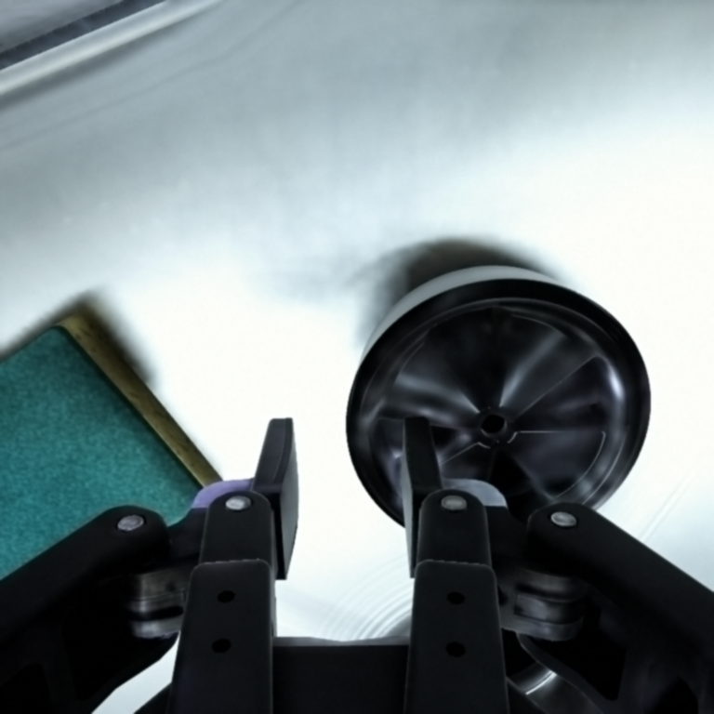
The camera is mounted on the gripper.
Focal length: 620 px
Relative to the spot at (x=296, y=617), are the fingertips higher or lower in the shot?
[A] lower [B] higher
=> B
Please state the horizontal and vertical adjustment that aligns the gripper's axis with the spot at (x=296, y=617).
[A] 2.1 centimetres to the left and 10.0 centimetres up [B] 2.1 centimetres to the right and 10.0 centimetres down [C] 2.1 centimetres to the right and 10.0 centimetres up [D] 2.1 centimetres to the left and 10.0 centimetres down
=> D
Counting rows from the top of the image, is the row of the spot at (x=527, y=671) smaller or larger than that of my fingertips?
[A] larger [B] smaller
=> A
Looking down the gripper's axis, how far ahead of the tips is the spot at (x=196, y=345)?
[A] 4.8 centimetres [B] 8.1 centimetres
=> A
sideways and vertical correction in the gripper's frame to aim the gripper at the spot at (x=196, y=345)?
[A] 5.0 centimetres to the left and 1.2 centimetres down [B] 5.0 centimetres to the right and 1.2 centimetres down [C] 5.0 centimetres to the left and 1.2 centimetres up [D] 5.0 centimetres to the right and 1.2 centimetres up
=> C
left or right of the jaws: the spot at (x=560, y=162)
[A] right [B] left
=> A
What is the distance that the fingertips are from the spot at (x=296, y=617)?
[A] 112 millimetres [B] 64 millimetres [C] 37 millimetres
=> A
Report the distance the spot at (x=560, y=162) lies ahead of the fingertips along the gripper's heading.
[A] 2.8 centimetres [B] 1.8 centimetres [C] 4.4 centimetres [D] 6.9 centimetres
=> C
